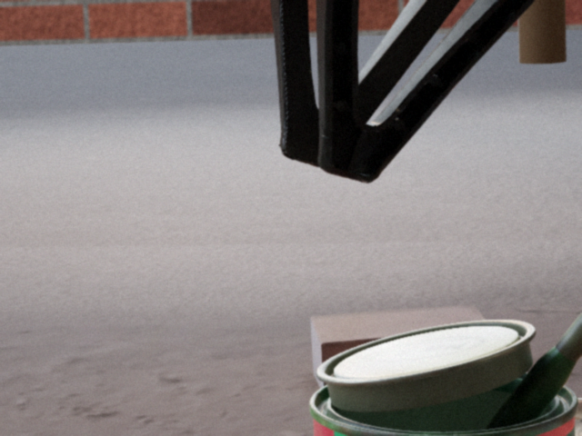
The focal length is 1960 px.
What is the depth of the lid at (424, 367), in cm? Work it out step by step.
Actual size ≈ 6.9 cm
Opposite edges: (327, 387), (529, 346)
Size in the image = sqrt((529 - 327)^2 + (387 - 346)^2) = 206 px
Distance from the camera = focal length * actual size / size in the image = 1960 * 6.9 / 206 = 65.7 cm
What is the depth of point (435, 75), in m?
0.48
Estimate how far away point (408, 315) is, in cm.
118.4
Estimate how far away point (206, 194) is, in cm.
196.2
